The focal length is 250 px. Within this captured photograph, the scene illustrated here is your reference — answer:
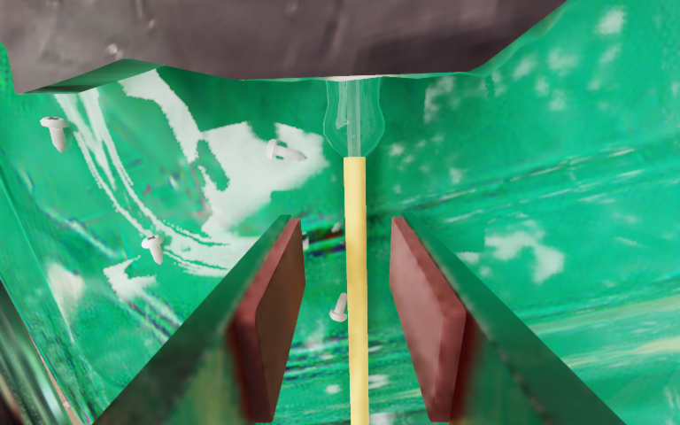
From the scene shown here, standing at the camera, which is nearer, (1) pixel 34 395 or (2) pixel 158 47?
(2) pixel 158 47

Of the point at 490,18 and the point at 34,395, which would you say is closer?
the point at 490,18

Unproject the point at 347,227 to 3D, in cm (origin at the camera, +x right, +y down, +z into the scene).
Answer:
(0.2, 0.5, 7.8)

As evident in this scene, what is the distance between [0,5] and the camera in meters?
0.060

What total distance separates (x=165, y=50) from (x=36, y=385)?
172 millimetres

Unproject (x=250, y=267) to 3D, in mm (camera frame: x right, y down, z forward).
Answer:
(-17, 10, 47)

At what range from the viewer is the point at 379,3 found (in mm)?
38

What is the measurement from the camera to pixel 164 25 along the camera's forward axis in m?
0.051

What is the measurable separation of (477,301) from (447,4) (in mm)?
41

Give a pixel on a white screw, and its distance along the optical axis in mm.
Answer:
(59, 123), 90 mm

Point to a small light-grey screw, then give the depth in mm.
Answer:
(342,302), 91 mm

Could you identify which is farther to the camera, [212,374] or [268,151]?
[268,151]

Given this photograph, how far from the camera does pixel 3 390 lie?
0.372ft

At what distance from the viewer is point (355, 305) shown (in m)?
0.081

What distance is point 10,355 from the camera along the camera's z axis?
0.115 m

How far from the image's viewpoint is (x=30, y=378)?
0.119m

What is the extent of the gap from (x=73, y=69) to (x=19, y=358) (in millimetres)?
146

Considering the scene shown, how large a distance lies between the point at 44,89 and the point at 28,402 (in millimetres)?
149

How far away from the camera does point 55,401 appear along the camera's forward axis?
124 millimetres
